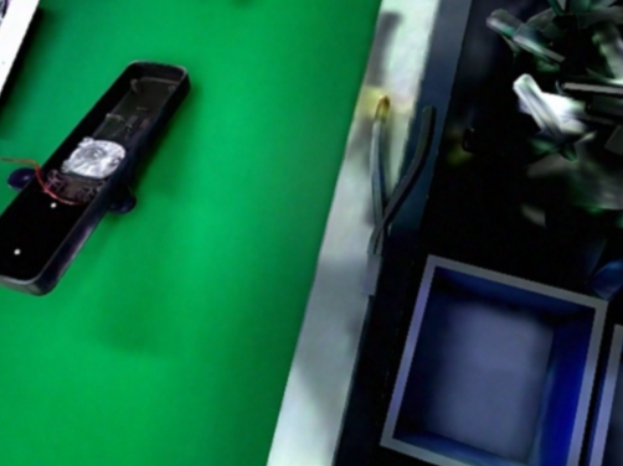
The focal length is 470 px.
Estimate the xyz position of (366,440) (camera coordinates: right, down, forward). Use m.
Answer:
(0.116, 0.437, 0.991)

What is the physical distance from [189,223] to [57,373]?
0.572ft

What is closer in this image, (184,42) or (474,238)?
(474,238)

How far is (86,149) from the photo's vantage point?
39.2 centimetres

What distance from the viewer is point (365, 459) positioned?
0.984 meters

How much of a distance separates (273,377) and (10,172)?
0.331 meters

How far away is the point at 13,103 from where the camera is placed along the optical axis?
0.485 m

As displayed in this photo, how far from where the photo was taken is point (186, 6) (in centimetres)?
47.9

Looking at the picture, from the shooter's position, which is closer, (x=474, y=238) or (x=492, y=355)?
(x=492, y=355)

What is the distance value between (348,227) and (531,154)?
0.145 metres

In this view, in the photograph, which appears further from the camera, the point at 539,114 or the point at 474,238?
the point at 474,238

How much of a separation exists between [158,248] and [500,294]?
291mm

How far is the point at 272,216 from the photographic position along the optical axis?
417 mm

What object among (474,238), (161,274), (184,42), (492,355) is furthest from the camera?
(184,42)

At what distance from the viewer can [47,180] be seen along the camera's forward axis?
378 mm

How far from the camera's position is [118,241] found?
0.434m

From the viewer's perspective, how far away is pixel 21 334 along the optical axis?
1.402 feet

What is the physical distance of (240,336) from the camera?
1.306ft

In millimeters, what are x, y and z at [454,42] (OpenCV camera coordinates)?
(351, -467, 1160)

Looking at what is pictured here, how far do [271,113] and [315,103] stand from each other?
4.3 centimetres

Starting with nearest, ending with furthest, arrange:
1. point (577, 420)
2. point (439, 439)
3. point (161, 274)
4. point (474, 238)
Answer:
point (577, 420) → point (439, 439) → point (474, 238) → point (161, 274)

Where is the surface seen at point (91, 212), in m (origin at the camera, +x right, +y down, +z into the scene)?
(-0.162, -0.015, 0.347)

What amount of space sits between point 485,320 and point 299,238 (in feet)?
0.540
